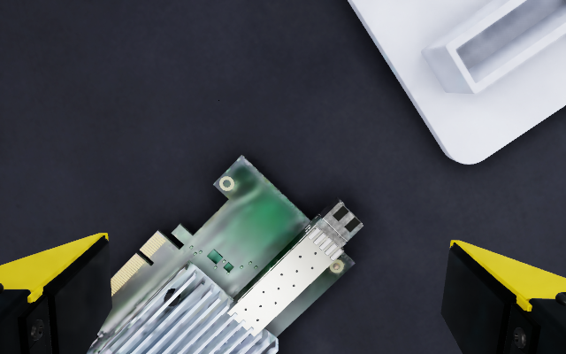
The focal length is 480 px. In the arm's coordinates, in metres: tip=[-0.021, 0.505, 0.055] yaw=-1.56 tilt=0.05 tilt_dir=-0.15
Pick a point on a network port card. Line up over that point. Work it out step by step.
Network port card: at (256, 216)
Where the gripper would land: (274, 208)
Offset right in the picture ≈ -0.007 m
Offset up in the picture ≈ -0.004 m
Picture right, in the arm's axes = (cos(yaw), sin(yaw)) = (cos(-1.56), sin(-1.56)) = (0.011, -1.000)
Picture up, in the arm's axes = (-sin(yaw), cos(yaw)) = (1.000, 0.011)
Move = offset right * picture right + offset up * picture up = -0.007 * (0.011, -1.000) + (-0.004) * (1.000, 0.011) = (-0.004, 0.007) m
Target = tip + move = (-0.021, 0.505) + (-0.004, 0.007) = (-0.025, 0.512) m
Length of the move = sqrt((-0.004)^2 + 0.007^2) = 0.008 m
Lined up to begin with (within 0.02 m)? 0.008 < 0.02, so yes
